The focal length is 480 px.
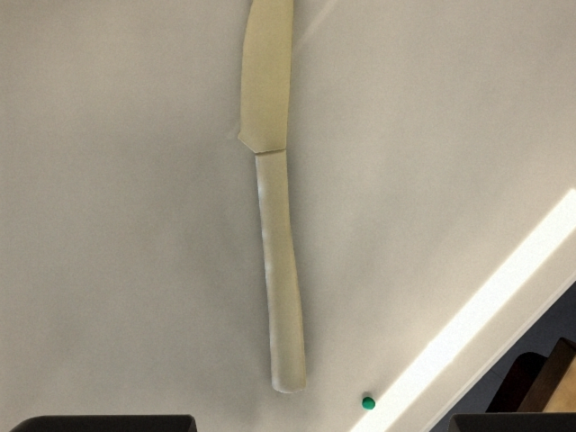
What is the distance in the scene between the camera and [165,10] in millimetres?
144

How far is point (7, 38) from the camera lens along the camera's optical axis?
0.484 feet

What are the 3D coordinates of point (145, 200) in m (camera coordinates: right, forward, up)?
(-0.046, 0.156, 0.005)

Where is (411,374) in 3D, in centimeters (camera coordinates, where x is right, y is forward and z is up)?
(4.3, 16.5, -5.5)

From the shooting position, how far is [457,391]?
0.17 meters

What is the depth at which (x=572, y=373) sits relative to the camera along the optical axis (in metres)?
0.30

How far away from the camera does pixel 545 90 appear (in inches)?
5.70

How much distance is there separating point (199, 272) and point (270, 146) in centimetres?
4.9

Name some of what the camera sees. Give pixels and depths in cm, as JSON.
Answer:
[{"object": "plastic knife", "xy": [289, 347], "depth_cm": 16.1}]

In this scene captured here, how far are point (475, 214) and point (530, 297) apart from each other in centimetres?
3.4

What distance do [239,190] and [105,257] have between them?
0.05 metres

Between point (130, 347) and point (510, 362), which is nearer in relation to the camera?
point (130, 347)

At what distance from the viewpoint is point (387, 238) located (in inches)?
6.14

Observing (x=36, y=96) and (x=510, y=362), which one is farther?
(x=510, y=362)

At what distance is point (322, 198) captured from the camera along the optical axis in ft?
0.51

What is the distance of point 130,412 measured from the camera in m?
0.17

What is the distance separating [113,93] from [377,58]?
3.23 inches
